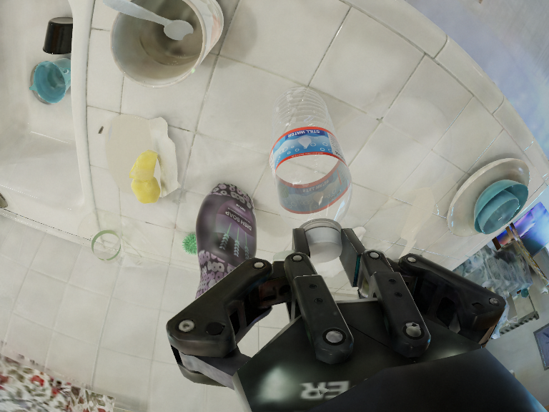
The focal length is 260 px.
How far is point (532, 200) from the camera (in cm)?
44.8
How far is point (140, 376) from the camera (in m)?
0.387
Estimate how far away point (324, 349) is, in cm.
6.5
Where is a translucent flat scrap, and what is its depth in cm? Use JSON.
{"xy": [422, 205], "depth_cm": 44.6}
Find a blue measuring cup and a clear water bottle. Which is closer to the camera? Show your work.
Blue measuring cup: at (47, 74), depth: about 37.2 cm
Clear water bottle: at (298, 157), depth: about 18.9 cm
Depths: 18.9 < 37.2
Closer: clear water bottle
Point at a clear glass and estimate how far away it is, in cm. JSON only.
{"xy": [94, 234], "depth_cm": 45.4}
